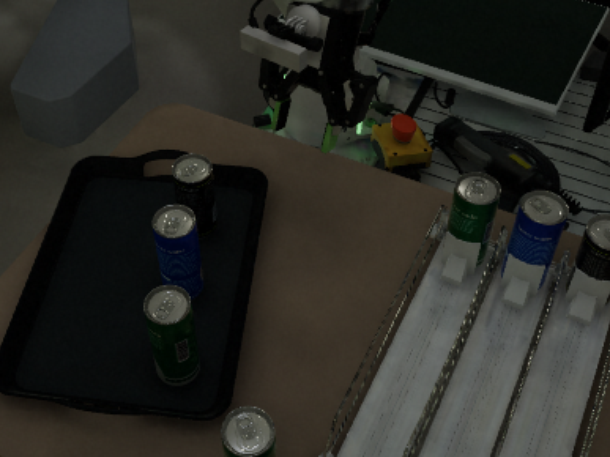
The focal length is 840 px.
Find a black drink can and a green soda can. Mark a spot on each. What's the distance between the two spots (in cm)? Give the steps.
Black drink can: pixel (602, 248), depth ≈ 93.2 cm
Green soda can: pixel (180, 364), depth ≈ 95.0 cm
Offset across the image ≈ 48.6 cm
Depth offset = 95.0 - 93.2 = 1.8 cm
Straight-line distance = √(offset across the image² + depth offset²) = √(48.6² + 1.8²) = 48.6 cm
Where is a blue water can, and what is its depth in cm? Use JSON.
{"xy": [538, 230], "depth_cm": 95.1}
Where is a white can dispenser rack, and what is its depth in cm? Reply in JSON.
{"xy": [528, 377], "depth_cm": 95.1}
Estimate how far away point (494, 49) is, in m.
1.525
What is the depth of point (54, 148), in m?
2.639
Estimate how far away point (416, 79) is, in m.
1.544
